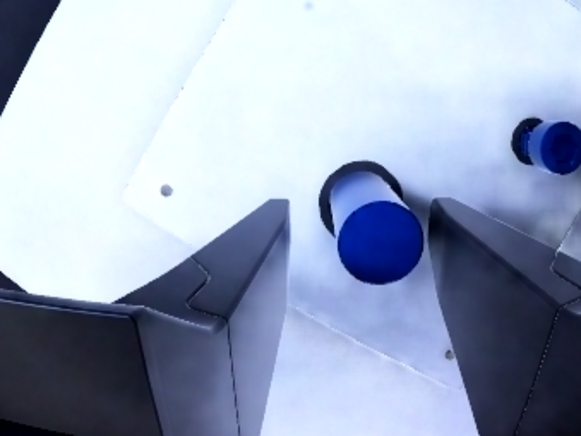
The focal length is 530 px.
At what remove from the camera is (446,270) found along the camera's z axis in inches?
3.74

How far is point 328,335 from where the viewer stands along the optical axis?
0.154 m

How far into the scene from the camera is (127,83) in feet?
0.463

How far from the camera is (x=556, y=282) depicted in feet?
0.210

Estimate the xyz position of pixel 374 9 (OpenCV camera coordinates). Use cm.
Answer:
(2.1, -5.2, 12.6)

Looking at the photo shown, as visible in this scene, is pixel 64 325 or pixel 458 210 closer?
pixel 64 325

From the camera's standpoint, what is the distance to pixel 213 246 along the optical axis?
8.0 cm

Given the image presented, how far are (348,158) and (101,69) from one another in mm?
74

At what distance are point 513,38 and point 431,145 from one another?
36mm

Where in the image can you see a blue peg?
(367, 251)

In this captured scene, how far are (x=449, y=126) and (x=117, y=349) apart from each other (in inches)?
4.46

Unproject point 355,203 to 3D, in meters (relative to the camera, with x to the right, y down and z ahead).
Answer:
(0.012, -0.003, 0.101)

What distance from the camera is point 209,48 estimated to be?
0.130 metres

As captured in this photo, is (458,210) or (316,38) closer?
(458,210)

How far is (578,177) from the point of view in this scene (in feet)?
0.436

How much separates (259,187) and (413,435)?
94 millimetres

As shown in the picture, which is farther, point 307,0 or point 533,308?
point 307,0

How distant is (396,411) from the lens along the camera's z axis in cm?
15.8
